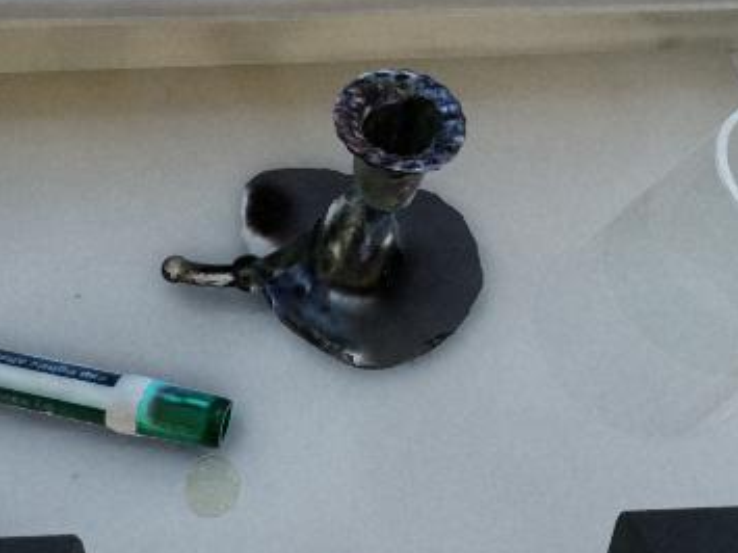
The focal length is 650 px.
**Question:** Distance from the dark candlestick at [404, 246] to the green marker at [102, 408]?
(A) 49.4 cm
(B) 24.7 cm
(C) 12.3 cm
**Answer:** (C)

**Question:** What distance separates the dark candlestick at [404, 246] from the camera?
(A) 25.8 cm
(B) 82.0 cm
(C) 46.0 cm
(D) 146.3 cm
**Answer:** (A)

**Question:** Is pixel [248, 244] out past 16 cm from the camera?
(A) Yes
(B) No
**Answer:** (A)

